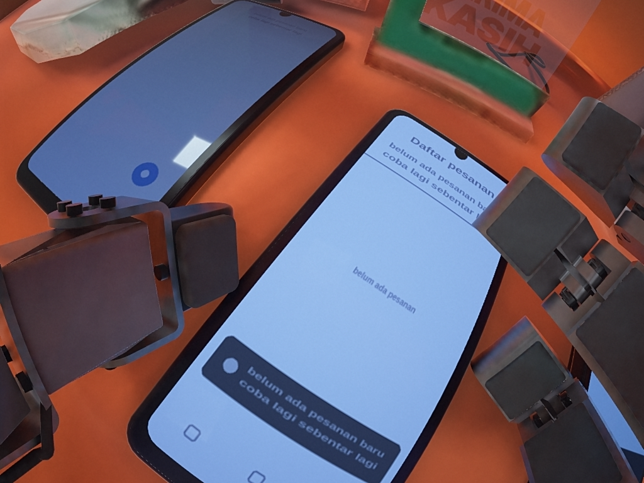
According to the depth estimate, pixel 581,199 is 78 millimetres from the camera.
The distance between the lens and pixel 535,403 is 78 millimetres.
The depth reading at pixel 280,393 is 82 millimetres.
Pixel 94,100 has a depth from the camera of 115 millimetres.
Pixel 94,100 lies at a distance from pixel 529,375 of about 199 millimetres.
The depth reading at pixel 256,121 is 125 millimetres.
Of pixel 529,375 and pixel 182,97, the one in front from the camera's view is pixel 529,375.
